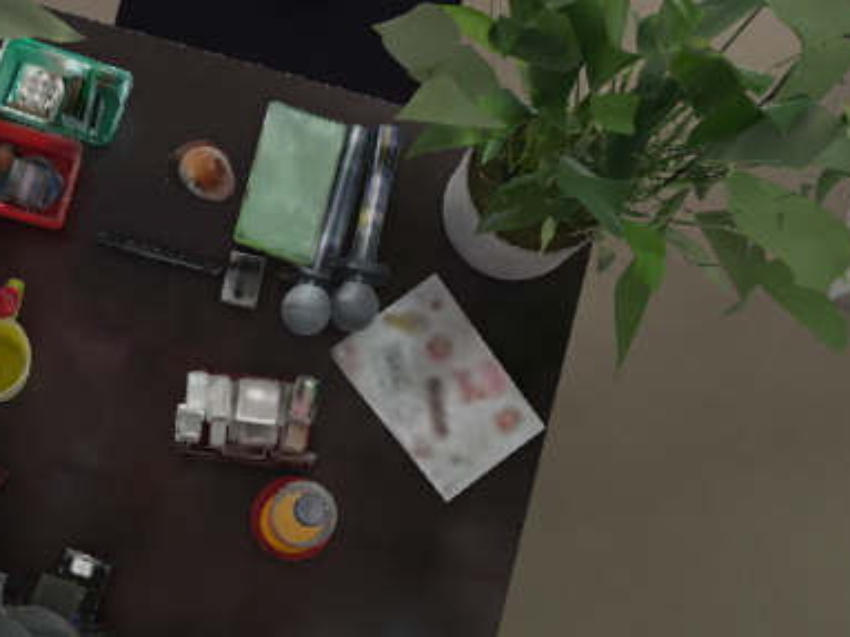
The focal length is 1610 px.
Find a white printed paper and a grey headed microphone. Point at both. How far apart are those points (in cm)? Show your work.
White printed paper: at (422, 393), depth ≈ 176.0 cm
Grey headed microphone: at (358, 309), depth ≈ 171.8 cm
Gap across the image ≈ 11.9 cm
Depth gap = 176.0 − 171.8 = 4.2 cm
Distance = √(gap across the image² + depth gap²) = √(11.9² + 4.2²) = 12.6 cm
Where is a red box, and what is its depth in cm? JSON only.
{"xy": [52, 145], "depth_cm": 177.9}
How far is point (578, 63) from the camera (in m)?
1.423
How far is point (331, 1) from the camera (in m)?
2.149
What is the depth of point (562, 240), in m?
1.650
